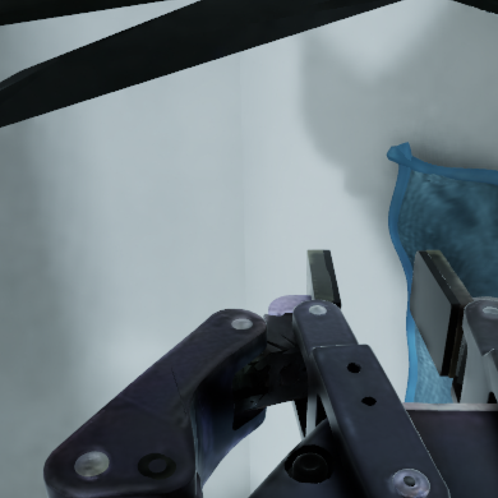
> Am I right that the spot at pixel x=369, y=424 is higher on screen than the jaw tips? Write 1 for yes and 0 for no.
0
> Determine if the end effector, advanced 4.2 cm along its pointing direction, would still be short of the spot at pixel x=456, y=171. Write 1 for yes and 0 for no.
0
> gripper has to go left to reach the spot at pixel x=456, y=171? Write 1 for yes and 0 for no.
0
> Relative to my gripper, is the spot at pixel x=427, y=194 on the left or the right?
Right
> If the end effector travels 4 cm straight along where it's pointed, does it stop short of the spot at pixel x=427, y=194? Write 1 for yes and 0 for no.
0
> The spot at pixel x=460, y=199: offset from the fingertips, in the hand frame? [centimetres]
3 cm right, 2 cm up, 2 cm forward
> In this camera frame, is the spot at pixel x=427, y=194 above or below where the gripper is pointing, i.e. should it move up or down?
Up
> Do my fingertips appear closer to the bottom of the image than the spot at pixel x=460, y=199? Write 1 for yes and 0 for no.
1
